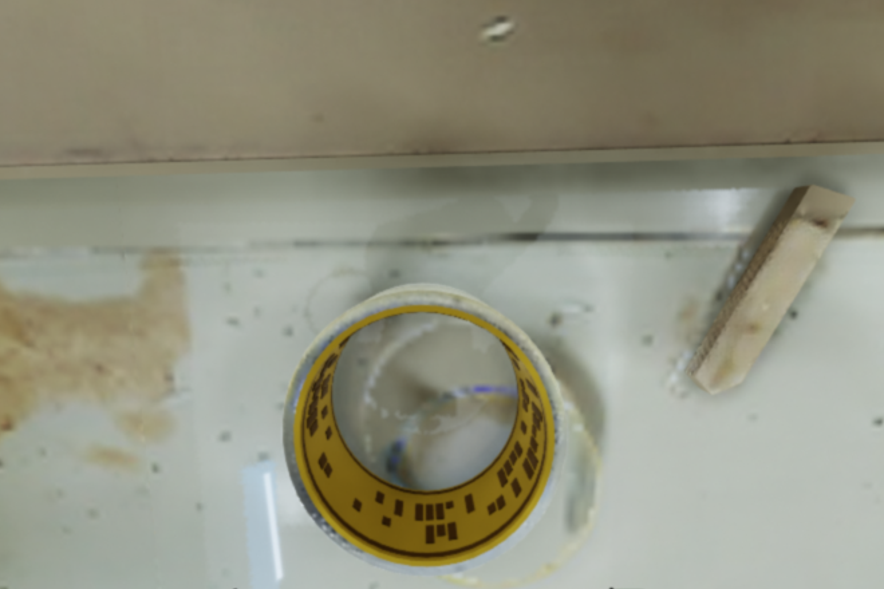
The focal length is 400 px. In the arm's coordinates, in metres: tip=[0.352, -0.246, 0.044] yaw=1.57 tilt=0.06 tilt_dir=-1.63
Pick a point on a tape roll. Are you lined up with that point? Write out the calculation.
Tape roll: at (505, 487)
Where the gripper would land: (433, 469)
Gap right in the image ≈ 0.027 m
Gap up in the image ≈ 0.008 m (as if seen from straight overhead; perspective puts the point's pixel below the landing spot)
Image right, in the arm's axes = (cos(yaw), sin(yaw)) = (cos(1.57), sin(1.57)) = (0.001, 1.000)
Image up, in the arm's axes = (-sin(yaw), cos(yaw)) = (-1.000, 0.001)
Move = gap right · image right + gap up · image up = 0.027 · (0.001, 1.000) + 0.008 · (-1.000, 0.001) = (-0.008, 0.027) m
New position = tip + move = (0.352, -0.246) + (-0.008, 0.027) = (0.344, -0.219) m
Distance to move = √((-0.008)² + 0.027²) = 0.028 m
Lined up (within 0.02 m)? 0.028 ≥ 0.02, so no
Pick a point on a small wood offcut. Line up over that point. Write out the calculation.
Small wood offcut: at (777, 280)
Where the gripper would land: (433, 469)
Gap right in the image ≈ 0.128 m
Gap up in the image ≈ 0.079 m
Image right, in the arm's axes = (cos(yaw), sin(yaw)) = (cos(1.57), sin(1.57)) = (0.001, 1.000)
Image up, in the arm's axes = (-sin(yaw), cos(yaw)) = (-1.000, 0.001)
Move = gap right · image right + gap up · image up = 0.128 · (0.001, 1.000) + 0.079 · (-1.000, 0.001) = (-0.079, 0.128) m
New position = tip + move = (0.352, -0.246) + (-0.079, 0.128) = (0.273, -0.118) m
Distance to move = √((-0.079)² + 0.128²) = 0.150 m
Lined up already (within 0.02 m)? 0.150 ≥ 0.02, so no
